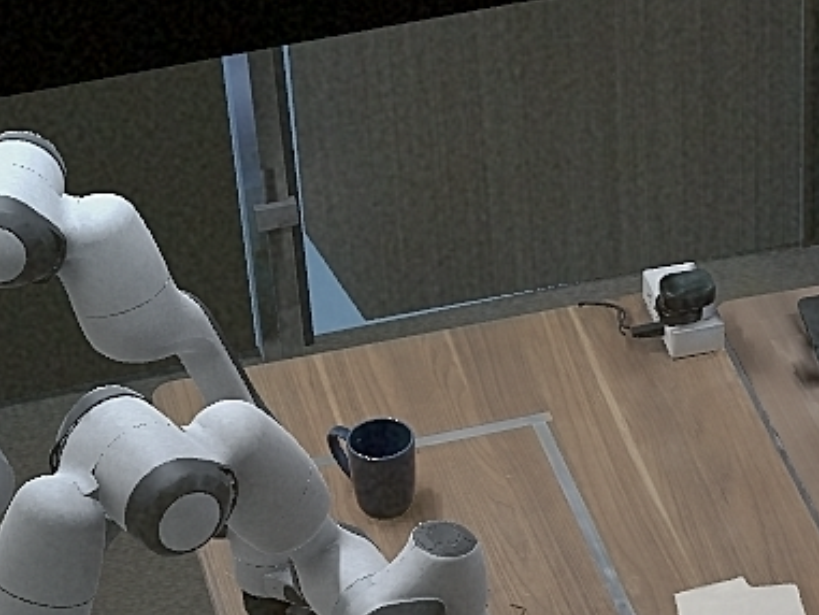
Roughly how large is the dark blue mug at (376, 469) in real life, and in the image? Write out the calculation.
True size ~ 12.7 cm
Endpoints: (366, 419), (388, 520)
Apparent size = sqrt((388 - 366)**2 + (520 - 419)**2) = 103 px
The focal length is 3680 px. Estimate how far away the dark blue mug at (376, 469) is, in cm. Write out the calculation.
Depth = focal length * true size / apparent size = 3680 * 12.7 / 103 = 453.7 cm
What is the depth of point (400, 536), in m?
4.528
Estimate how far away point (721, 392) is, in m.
4.735
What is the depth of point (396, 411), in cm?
471.4
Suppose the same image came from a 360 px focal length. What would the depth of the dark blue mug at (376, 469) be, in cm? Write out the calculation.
Depth = focal length * true size / apparent size = 360 * 12.7 / 103 = 44.4 cm
